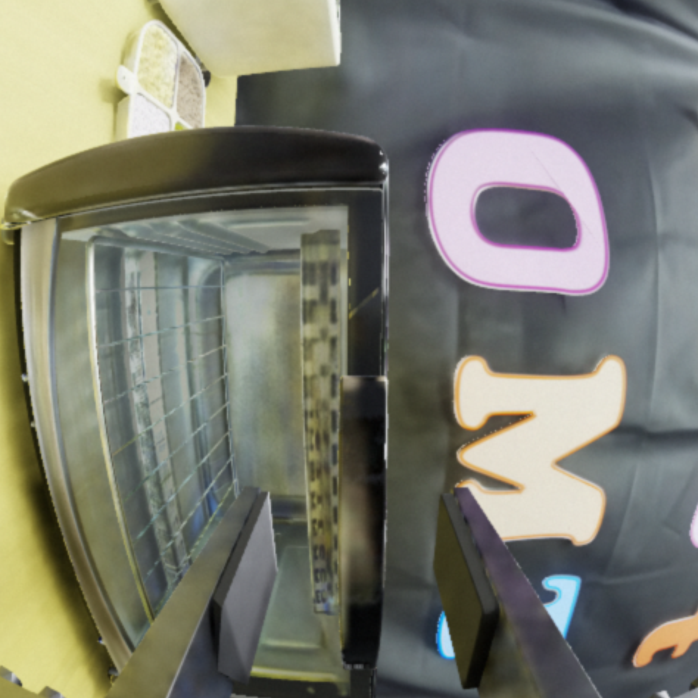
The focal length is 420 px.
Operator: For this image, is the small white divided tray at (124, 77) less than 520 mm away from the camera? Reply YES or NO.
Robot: YES
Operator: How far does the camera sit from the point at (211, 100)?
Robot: 474 mm
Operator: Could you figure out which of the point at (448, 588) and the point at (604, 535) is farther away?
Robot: the point at (604, 535)
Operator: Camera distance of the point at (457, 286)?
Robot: 647 mm
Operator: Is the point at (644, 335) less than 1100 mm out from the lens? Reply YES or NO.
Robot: YES
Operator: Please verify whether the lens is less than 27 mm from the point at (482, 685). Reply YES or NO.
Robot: NO
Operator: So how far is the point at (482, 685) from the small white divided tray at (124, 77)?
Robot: 382 mm
